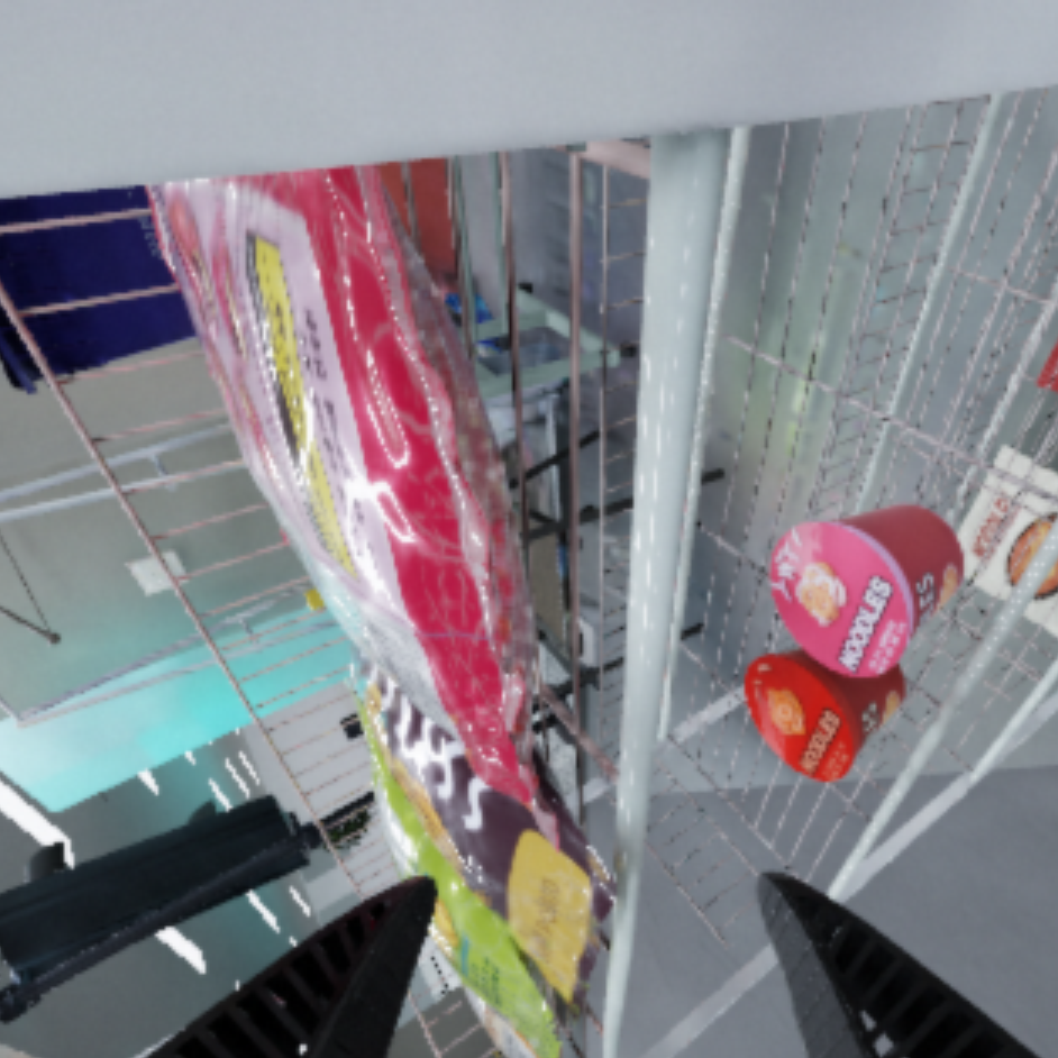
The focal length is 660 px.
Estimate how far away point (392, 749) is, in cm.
29.0
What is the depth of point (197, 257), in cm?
17.2
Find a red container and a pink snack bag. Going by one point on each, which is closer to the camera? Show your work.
Red container: pixel (864, 561), depth ≈ 34.0 cm
Pink snack bag: pixel (328, 372), depth ≈ 12.2 cm
Comparison: 12.2 < 34.0
Closer to the camera: pink snack bag
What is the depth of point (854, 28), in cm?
8.3
